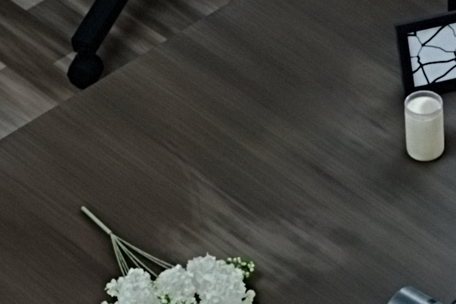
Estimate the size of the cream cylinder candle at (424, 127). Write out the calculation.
Actual span ≈ 9.5 cm
Edges: (423, 90), (426, 160)
Span in the image = sqrt((426 - 423)^2 + (160 - 90)^2) = 70 px
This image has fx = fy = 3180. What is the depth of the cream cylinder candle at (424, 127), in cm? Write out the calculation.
Depth = focal length * actual span / span in the image = 3180 * 9.5 / 70 = 431.6 cm
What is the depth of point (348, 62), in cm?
449.5
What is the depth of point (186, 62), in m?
4.511
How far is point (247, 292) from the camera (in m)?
4.100
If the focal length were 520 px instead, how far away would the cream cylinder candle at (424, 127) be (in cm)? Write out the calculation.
Depth = focal length * actual span / span in the image = 520 * 9.5 / 70 = 70.6 cm
